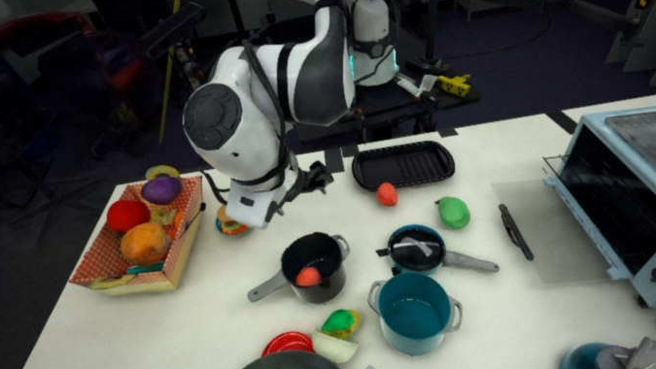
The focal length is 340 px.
Tell me if the teal pot @ 412,313 is beyond 1000 mm from the camera. Format: JSON
Answer: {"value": false}
Quick one: depth of the black tray @ 393,166 (mm)? Format: JSON
Answer: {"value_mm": 905}
Distance of the black pot @ 334,254 from the lens (mm)? Format: JSON
Answer: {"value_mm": 698}
am i right that the light blue toaster oven @ 599,192 is further from camera than the point at 422,367
Format: JSON
Answer: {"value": true}
How far is the pan lid @ 411,257 from where the picture was taken (mm)? Format: JSON
Answer: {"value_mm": 658}
Find out if the point at 300,209 is farther than 2000 mm from the camera
Format: JSON
Answer: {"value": false}
Could you estimate how far the point at 228,156 is from the camera (mm)? Format: JSON
Answer: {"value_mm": 368}
